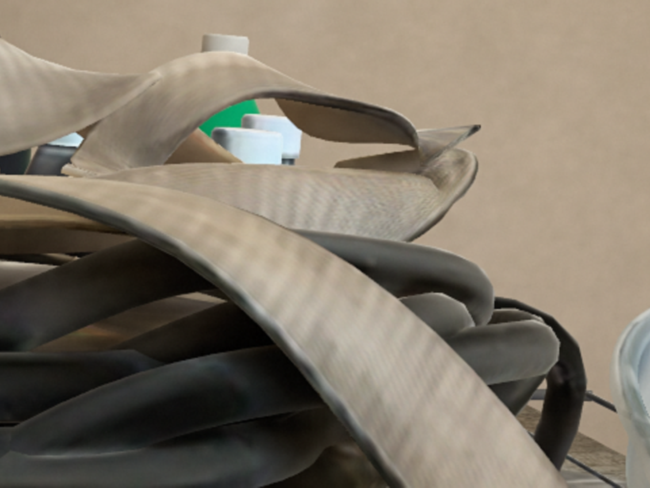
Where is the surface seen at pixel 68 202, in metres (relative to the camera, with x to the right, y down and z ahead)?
(-0.038, -0.006, 0.234)

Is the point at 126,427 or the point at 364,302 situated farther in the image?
the point at 364,302

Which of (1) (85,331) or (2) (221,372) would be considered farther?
(1) (85,331)

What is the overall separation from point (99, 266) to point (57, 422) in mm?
34

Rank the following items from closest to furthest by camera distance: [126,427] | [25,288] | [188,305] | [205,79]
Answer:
[126,427]
[25,288]
[205,79]
[188,305]

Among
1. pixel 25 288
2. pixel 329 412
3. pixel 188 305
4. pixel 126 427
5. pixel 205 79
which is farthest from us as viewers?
pixel 188 305

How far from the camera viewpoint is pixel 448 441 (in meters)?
0.258

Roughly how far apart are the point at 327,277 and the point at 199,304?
89 millimetres

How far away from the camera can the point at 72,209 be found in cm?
23.5

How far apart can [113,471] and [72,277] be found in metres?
0.038

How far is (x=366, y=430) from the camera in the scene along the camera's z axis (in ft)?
0.801

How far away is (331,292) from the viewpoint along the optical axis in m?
0.257

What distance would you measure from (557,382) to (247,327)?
0.206m

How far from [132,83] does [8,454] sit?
0.325 ft

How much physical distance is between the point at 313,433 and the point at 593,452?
2.609ft

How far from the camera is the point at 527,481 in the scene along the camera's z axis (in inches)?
10.58

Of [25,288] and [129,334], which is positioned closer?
[25,288]

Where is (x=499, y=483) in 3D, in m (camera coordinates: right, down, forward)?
(0.029, 0.040, 0.263)

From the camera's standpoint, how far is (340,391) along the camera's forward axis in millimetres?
243

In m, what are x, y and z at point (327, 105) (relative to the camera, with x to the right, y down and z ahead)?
(0.000, -0.028, 0.320)

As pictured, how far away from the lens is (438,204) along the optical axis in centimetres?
31.9

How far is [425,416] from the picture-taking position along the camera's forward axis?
25.7 cm

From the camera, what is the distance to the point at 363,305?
0.856 ft
